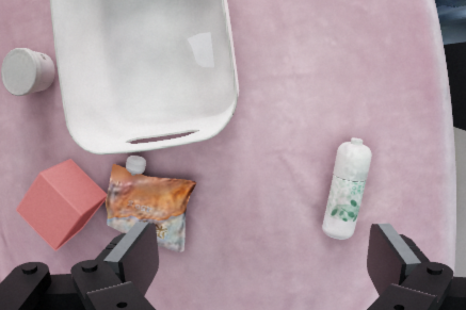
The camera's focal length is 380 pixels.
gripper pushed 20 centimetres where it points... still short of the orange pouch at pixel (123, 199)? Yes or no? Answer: Yes.
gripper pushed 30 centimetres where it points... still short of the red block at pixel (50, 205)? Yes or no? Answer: No.
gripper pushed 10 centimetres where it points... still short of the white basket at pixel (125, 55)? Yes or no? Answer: Yes.
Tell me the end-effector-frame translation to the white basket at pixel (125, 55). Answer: Left: 16.0 centimetres, then up: 9.2 centimetres, then forward: 27.2 centimetres.
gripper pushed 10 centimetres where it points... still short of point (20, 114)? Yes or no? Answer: Yes.
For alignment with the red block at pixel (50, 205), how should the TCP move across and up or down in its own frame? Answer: Left: 23.7 centimetres, then down: 7.1 centimetres.
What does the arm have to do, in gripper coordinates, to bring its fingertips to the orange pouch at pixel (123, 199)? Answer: Left: 16.3 centimetres, then down: 7.3 centimetres, then forward: 25.0 centimetres.
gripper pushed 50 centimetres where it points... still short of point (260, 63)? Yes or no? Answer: No.
